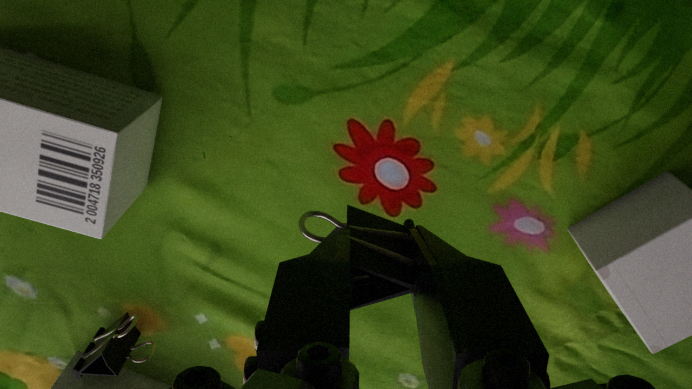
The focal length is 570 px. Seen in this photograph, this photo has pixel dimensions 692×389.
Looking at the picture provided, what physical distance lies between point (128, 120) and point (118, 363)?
107 millimetres

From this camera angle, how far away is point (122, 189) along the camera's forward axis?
0.603ft

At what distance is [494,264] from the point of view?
0.326 ft

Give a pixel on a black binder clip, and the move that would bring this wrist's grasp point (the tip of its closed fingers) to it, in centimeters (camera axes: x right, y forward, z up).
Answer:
(370, 257), offset (-0.3, -1.9, -0.3)

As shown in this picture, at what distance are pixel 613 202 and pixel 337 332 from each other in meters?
0.168

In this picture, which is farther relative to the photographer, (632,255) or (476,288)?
(632,255)

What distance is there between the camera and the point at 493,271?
3.80 inches

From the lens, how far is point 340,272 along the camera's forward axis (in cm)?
9.5

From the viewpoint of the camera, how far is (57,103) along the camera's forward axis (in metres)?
0.168

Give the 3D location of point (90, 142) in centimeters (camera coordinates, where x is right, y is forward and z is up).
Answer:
(-7.4, 16.5, 1.5)

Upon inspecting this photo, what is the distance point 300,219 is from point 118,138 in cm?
7.4

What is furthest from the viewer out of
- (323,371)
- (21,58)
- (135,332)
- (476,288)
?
(135,332)

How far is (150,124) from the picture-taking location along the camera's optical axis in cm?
19.4

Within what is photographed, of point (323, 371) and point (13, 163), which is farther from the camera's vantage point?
point (13, 163)

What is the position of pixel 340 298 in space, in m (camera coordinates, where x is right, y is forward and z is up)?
(-0.001, 0.086, -0.016)

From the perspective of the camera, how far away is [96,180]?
17.0 centimetres

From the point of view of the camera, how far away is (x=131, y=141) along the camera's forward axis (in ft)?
0.585
